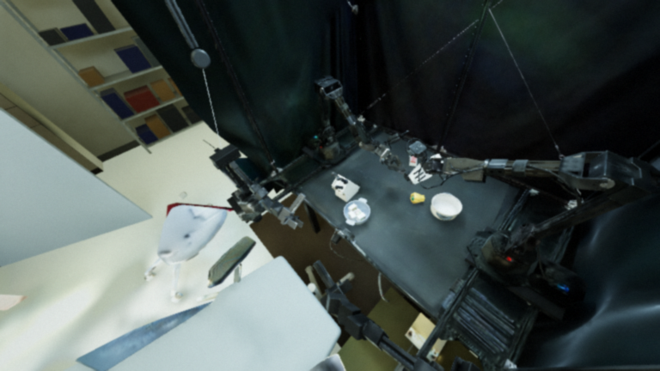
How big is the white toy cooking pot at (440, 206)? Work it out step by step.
Real size ≈ 12.0 cm
Edge pixels: (434, 196), (456, 215)
Size in the image = sqrt((456 - 434)^2 + (215 - 196)^2) = 29 px
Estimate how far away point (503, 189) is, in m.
0.964
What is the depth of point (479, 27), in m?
0.742
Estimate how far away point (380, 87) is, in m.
1.230
